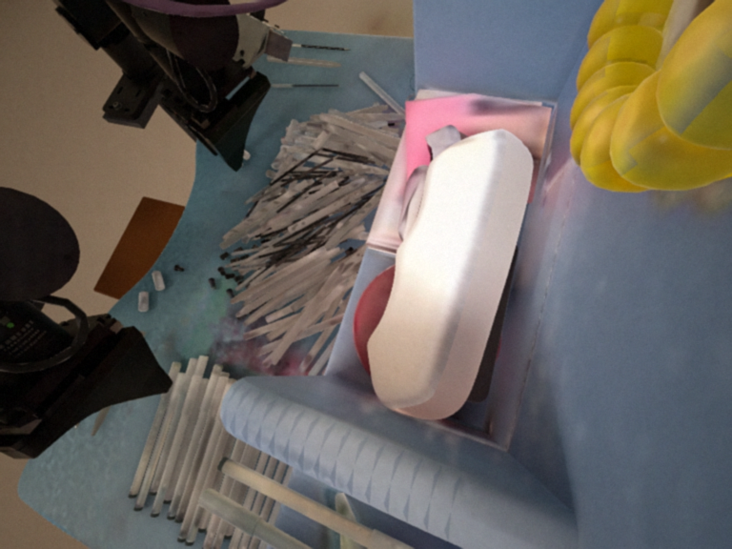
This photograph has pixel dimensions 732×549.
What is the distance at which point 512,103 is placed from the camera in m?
0.227

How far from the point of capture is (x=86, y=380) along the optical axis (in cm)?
23.1

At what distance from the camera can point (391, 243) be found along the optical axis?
21.4 cm

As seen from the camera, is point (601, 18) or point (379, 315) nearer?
point (601, 18)

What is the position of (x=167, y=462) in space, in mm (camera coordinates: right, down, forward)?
(-215, 203, 347)

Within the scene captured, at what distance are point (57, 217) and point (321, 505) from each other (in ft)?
0.725

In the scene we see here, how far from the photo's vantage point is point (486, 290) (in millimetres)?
141

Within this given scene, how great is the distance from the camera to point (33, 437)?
0.200 metres

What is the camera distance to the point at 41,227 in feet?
0.553

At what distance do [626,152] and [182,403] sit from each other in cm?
44.3

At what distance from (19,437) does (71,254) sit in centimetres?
12.1

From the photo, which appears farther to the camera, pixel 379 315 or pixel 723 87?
pixel 379 315

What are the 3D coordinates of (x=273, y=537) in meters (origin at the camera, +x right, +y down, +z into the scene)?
(-0.054, 0.153, 0.188)

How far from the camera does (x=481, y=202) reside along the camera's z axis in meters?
0.144

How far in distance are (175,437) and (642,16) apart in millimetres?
460

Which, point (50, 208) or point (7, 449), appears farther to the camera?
point (7, 449)

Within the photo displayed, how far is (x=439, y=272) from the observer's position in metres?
0.148
